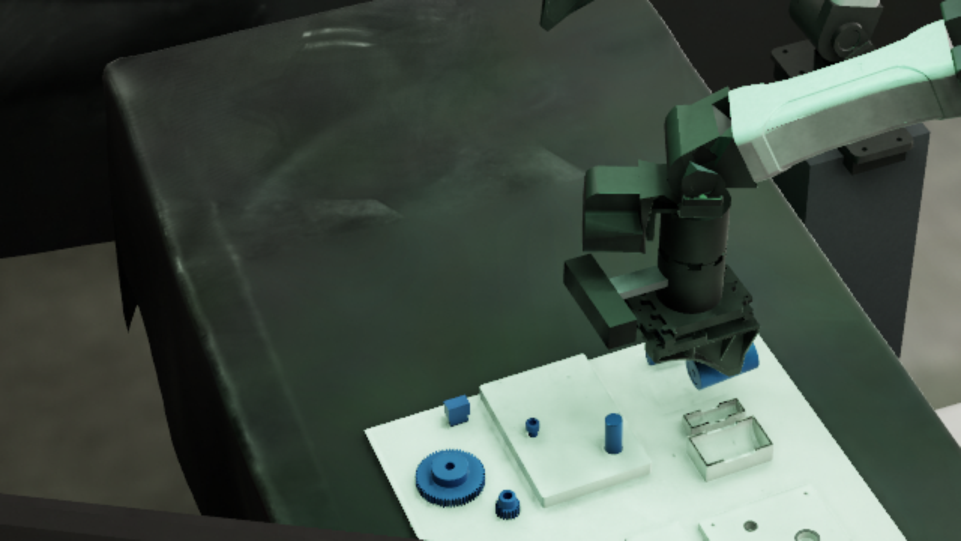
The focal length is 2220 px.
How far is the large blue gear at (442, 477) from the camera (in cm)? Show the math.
Physical size ≈ 6.1 cm
Edges: (416, 477), (485, 477)
Apparent size = 485 − 416 = 69 px
Depth = focal length × physical size ÷ apparent size = 2220 × 6.1 ÷ 69 = 196.3 cm
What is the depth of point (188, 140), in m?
2.348
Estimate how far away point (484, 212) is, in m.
2.249
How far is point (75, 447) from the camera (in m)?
3.050
